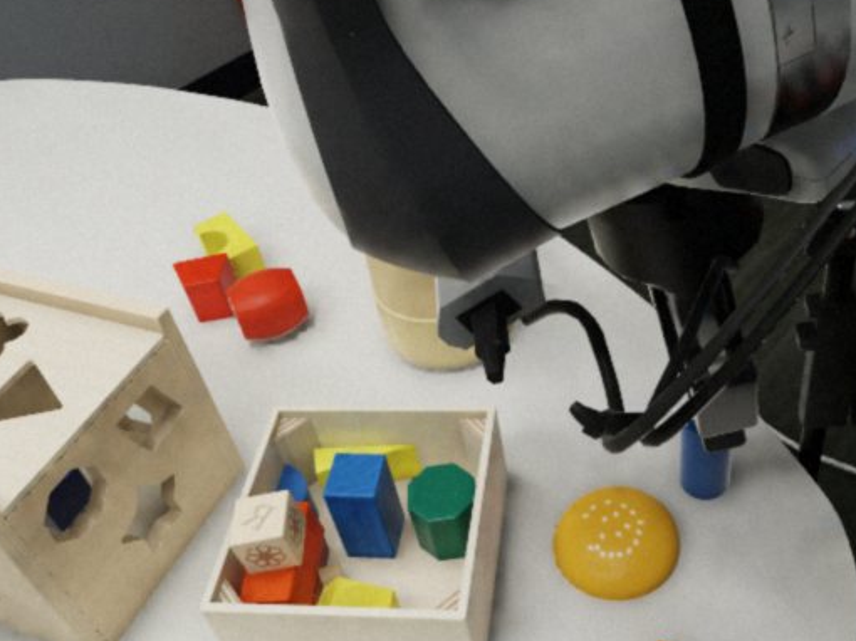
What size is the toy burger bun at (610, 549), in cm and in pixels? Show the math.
Physical size ≈ 6.8 cm
Opposite edges: (574, 587), (659, 501)
Size in pixels = √((659 − 574)² + (587 − 501)²) = 121 px
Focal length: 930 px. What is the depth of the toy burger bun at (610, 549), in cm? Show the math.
Depth = focal length × physical size ÷ size in pixels = 930 × 6.8 ÷ 121 = 52.3 cm
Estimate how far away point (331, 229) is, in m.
0.771
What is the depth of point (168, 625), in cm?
51.5
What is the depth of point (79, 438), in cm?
45.7
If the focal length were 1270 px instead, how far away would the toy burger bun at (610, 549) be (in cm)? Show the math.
Depth = focal length × physical size ÷ size in pixels = 1270 × 6.8 ÷ 121 = 71.4 cm
